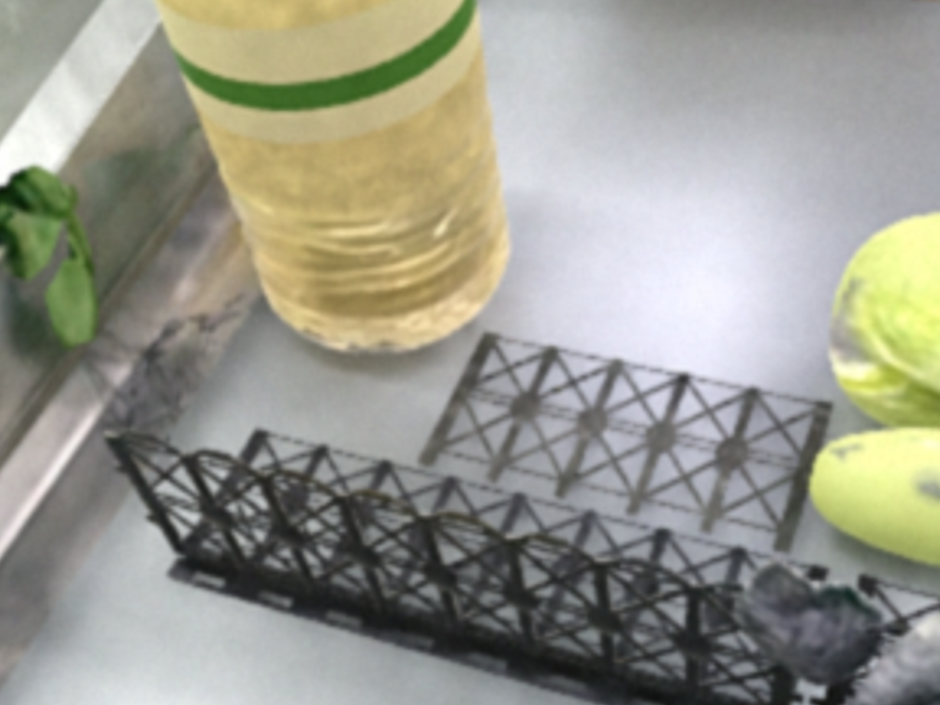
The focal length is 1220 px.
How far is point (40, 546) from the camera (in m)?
0.675
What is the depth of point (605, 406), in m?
0.742
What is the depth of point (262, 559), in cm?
70.0
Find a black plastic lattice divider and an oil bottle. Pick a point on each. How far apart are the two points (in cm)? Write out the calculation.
Black plastic lattice divider: pixel (693, 700), depth ≈ 61.6 cm
Oil bottle: pixel (318, 161), depth ≈ 64.1 cm
Gap in the image plane ≈ 34.1 cm
Depth gap = 64.1 - 61.6 = 2.5 cm
Total distance = sqrt(gap in the image plane^2 + depth gap^2) = sqrt(34.1^2 + 2.5^2) = 34.2 cm
